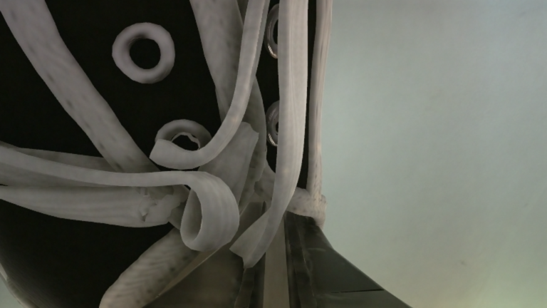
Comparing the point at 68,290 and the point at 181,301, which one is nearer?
the point at 181,301

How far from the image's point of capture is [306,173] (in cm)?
11.1

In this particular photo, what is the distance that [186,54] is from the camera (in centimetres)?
8.7

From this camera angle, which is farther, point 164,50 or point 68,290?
point 68,290

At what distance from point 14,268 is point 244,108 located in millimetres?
61

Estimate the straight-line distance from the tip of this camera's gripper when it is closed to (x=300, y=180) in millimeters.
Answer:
35

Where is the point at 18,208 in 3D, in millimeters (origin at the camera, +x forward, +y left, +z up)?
(98, 46, -10)

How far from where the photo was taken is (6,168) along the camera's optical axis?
0.303ft

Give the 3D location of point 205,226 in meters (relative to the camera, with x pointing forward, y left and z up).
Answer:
(0.082, 0.010, -0.011)

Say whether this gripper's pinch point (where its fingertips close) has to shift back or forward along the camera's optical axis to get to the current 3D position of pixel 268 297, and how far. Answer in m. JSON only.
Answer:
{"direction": "forward", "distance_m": 0.027}

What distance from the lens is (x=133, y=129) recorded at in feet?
0.292

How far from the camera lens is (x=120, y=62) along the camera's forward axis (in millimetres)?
85

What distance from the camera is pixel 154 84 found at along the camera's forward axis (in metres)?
0.087

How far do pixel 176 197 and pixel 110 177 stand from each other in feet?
0.045

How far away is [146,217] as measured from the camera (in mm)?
94

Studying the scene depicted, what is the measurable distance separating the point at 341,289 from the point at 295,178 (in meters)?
0.019

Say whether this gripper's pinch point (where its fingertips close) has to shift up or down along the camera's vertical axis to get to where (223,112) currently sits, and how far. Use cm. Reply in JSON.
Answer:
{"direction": "up", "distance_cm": 1.9}

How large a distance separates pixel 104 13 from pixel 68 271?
0.048 m

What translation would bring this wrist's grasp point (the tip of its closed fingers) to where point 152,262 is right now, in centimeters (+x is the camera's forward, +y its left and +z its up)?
(-4.4, 2.2, -0.8)

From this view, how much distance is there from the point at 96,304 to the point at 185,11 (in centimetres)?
6.0

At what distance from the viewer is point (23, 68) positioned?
8.6 centimetres

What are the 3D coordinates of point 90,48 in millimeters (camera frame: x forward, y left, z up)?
(85, 29, 17)

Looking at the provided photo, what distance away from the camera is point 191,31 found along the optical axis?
8.7 cm
